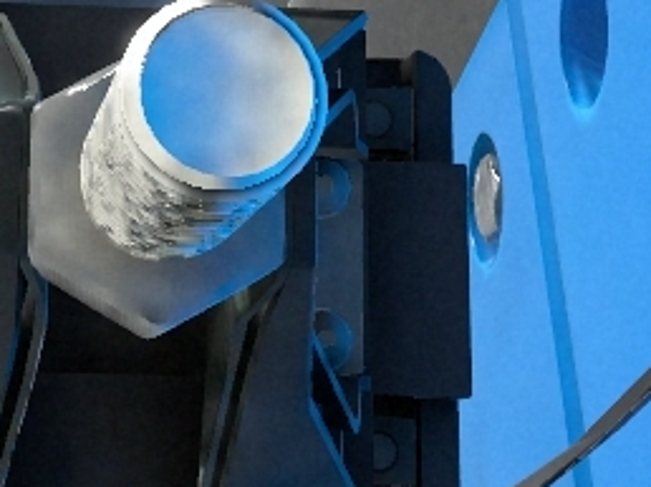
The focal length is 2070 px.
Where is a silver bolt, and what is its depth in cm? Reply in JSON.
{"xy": [190, 122], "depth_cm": 15.1}
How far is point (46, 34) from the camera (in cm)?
27.3
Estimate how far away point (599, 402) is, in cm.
51.8
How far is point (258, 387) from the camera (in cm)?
21.4
